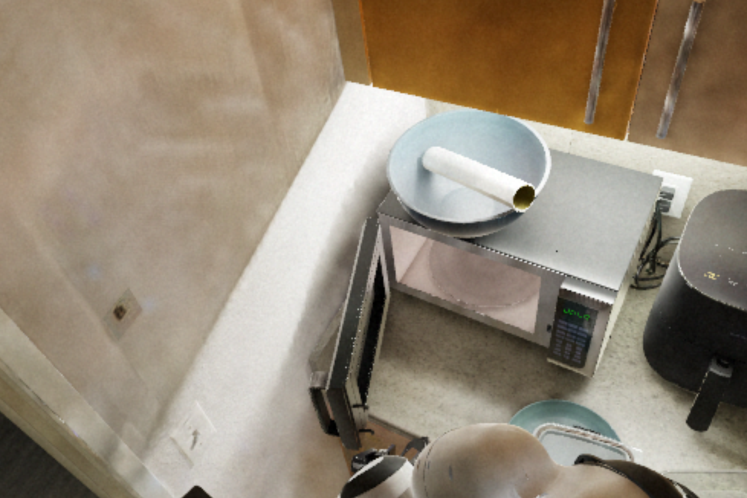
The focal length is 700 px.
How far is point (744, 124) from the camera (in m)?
0.890
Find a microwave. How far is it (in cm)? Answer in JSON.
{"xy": [570, 245], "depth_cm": 127.8}
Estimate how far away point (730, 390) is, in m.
1.277
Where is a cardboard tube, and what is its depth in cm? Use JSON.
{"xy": [442, 162], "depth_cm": 133.0}
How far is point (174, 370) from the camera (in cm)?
102.6
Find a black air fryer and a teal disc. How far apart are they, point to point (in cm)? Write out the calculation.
Black air fryer: pixel (734, 292), depth ≈ 114.6 cm
Teal disc: pixel (581, 414), depth ≈ 135.2 cm
Offset across the image ≈ 30.0 cm
Depth offset = 135.2 − 114.6 = 20.6 cm
Straight-line distance = √(offset across the image² + depth offset²) = √(30.0² + 20.6²) = 36.4 cm
